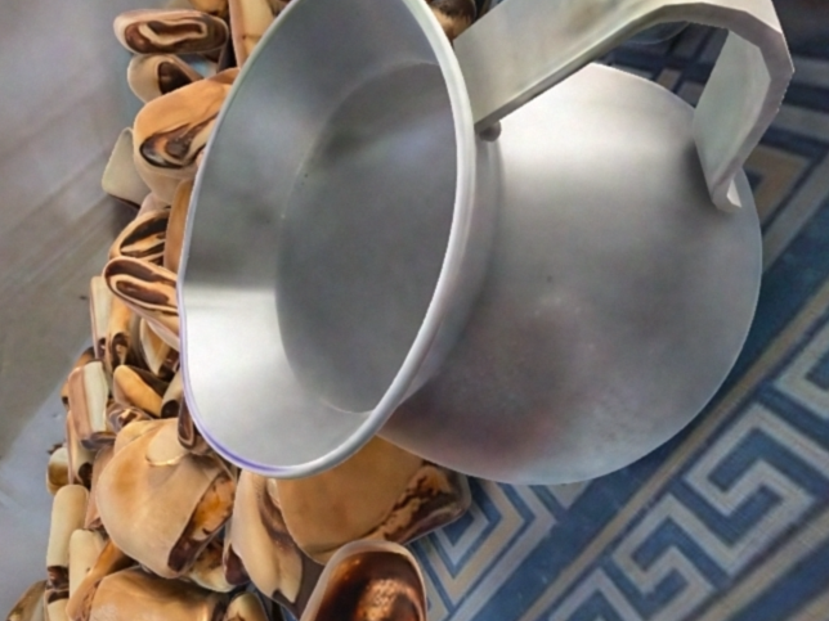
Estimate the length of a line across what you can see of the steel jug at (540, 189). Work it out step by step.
True size ≈ 19.5 cm
Endpoints: (194, 182), (752, 194)
Apparent size = √((752 − 194)² + (194 − 182)²) = 558 px
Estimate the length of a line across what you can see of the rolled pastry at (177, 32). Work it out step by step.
True size ≈ 11.4 cm
Endpoints: (114, 32), (227, 32)
Apparent size = 227 − 114 = 113 px
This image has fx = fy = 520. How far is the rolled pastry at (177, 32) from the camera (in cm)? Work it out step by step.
Distance = focal length × true size ÷ apparent size = 520 × 11.4 ÷ 113 = 52.5 cm
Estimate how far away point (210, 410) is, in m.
0.18
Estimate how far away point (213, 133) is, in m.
0.21
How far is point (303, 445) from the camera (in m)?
0.16
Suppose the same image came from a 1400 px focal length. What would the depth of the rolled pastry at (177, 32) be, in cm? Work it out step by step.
Distance = focal length × true size ÷ apparent size = 1400 × 11.4 ÷ 113 = 141.2 cm
